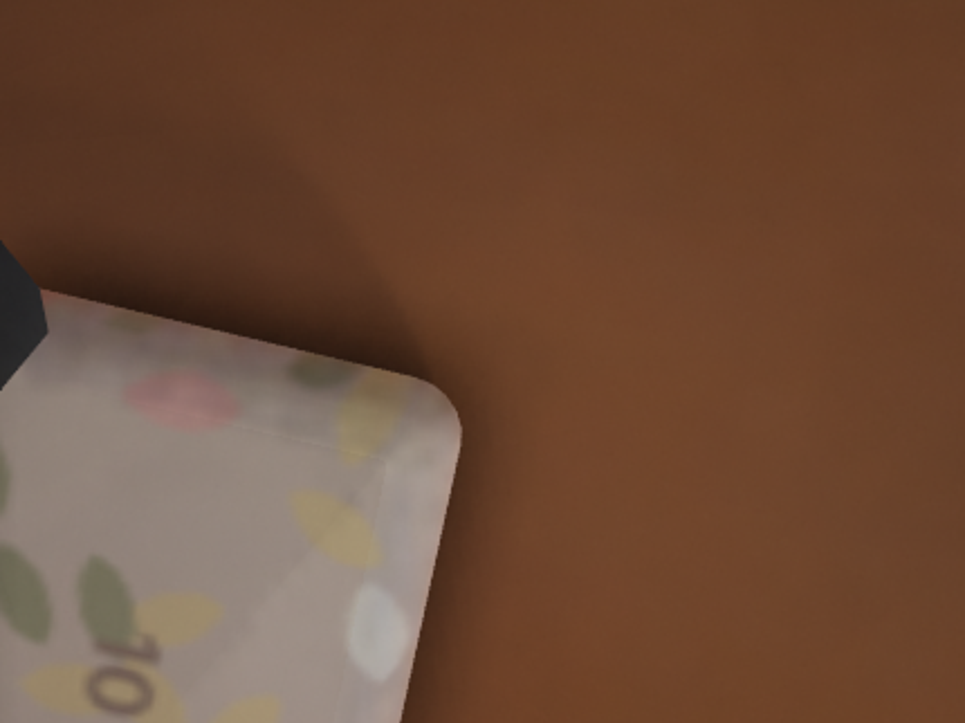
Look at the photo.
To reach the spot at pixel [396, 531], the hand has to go left.
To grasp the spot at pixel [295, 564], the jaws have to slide left.
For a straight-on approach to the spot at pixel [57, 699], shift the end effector 0.068 m to the left and 0.078 m down.
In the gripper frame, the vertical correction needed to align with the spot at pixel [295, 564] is 0.063 m down.
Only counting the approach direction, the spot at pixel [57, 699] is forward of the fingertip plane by 0.036 m.
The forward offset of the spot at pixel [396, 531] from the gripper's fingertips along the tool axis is 0.042 m.
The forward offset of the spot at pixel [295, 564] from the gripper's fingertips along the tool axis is 0.040 m.
